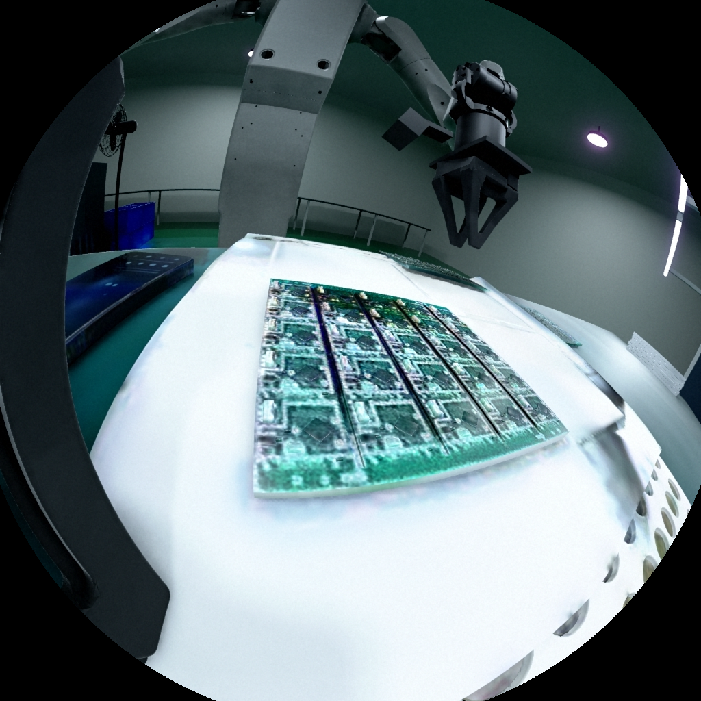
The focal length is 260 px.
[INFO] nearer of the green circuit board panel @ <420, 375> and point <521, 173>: The green circuit board panel @ <420, 375>
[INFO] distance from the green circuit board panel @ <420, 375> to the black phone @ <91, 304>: 16.0 cm
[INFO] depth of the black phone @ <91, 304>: 8.3 cm
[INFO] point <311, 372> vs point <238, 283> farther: Point <238, 283>
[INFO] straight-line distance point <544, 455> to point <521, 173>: 26.4 cm
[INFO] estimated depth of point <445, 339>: 11.9 cm
